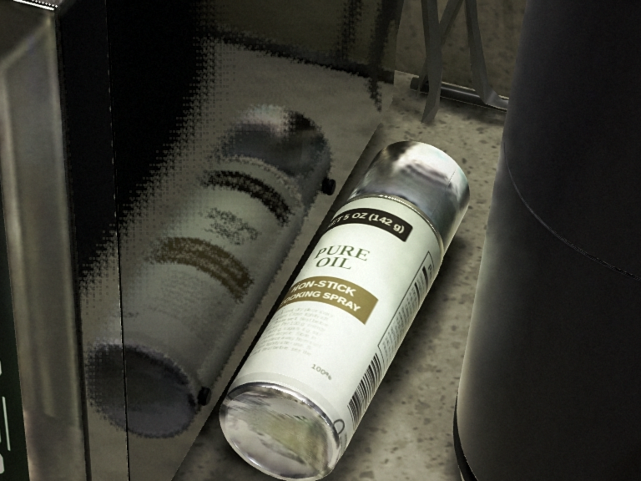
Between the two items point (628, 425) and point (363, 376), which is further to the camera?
point (363, 376)

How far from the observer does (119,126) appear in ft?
1.91

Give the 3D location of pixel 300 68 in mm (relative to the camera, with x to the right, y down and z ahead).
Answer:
(-8, -68, 753)

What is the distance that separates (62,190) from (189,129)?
0.312ft

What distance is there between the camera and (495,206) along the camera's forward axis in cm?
68.8

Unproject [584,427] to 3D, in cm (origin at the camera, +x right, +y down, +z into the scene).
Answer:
(9.4, 6.6, 67.2)

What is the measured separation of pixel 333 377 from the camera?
739 millimetres

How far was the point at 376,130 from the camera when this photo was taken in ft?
3.07

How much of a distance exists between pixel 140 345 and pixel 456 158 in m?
0.31

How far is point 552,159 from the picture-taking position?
63.0 cm

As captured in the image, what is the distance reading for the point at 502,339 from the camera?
689 mm

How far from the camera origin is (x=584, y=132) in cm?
61.1

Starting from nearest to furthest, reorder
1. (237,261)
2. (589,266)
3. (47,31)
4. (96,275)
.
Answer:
(47,31) → (96,275) → (589,266) → (237,261)

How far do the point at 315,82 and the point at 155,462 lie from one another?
0.18 m

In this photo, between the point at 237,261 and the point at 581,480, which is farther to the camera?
the point at 237,261

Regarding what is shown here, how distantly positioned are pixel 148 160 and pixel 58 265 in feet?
0.18

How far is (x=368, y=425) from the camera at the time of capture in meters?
0.79
